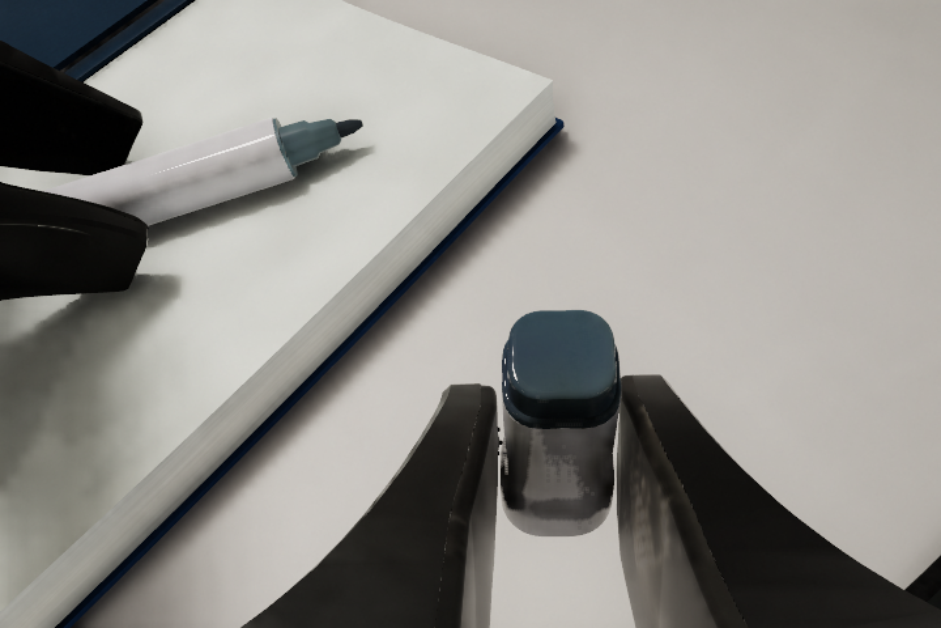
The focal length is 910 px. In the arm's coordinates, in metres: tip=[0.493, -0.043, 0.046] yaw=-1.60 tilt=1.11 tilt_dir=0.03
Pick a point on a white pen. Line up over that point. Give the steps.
White pen: pixel (203, 170)
Where the gripper would land: (596, 617)
Error right in the picture ≈ -0.092 m
Error up in the picture ≈ 0.111 m
Picture right, in the arm's axes = (cos(yaw), sin(yaw)) = (cos(-1.60), sin(-1.60)) = (-0.029, -1.000)
Picture up, in the arm's axes = (-sin(yaw), cos(yaw)) = (1.000, -0.029)
Move = error right × picture right + error up × picture up = -0.092 × (-0.029, -1.000) + 0.111 × (1.000, -0.029) = (0.114, 0.089) m
Target = tip + move = (0.493, -0.043) + (0.114, 0.089) = (0.607, 0.046) m
Distance to move = √(0.114² + 0.089²) = 0.145 m
Lined up before moving (within 0.02 m)? 0.145 ≥ 0.02, so no
